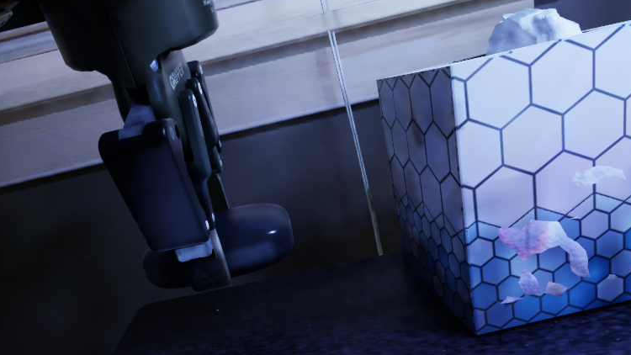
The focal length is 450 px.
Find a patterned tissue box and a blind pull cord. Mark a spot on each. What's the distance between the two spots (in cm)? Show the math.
Patterned tissue box: at (495, 151), depth ≈ 19.2 cm
Blind pull cord: at (337, 69), depth ≈ 37.8 cm
Offset across the image ≈ 11.1 cm
Depth offset = 37.8 - 19.2 = 18.6 cm
Straight-line distance = sqrt(offset across the image^2 + depth offset^2) = sqrt(11.1^2 + 18.6^2) = 21.7 cm
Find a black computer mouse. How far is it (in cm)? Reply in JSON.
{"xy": [259, 238], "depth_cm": 24.2}
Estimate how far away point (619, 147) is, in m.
0.195
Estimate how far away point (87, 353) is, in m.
0.491
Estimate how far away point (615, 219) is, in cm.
20.5
